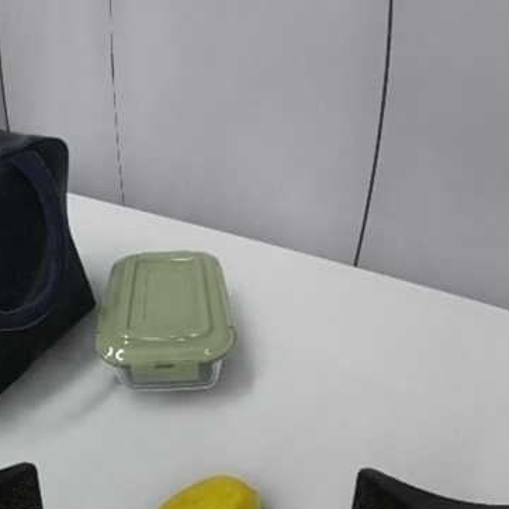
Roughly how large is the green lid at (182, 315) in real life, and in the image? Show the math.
Physical span: about 10.3 cm
Opposite edges: (98, 319), (231, 313)
Span in the image = sqrt((231 - 98)^2 + (319 - 313)^2) = 133 px
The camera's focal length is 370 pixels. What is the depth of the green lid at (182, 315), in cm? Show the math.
Depth = focal length * physical span / span in the image = 370 * 10.3 / 133 = 28.7 cm
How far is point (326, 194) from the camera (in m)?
0.432
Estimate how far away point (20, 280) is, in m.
0.240
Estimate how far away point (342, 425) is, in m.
0.247
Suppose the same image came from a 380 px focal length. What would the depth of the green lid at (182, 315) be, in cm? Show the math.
Depth = focal length * physical span / span in the image = 380 * 10.3 / 133 = 29.4 cm
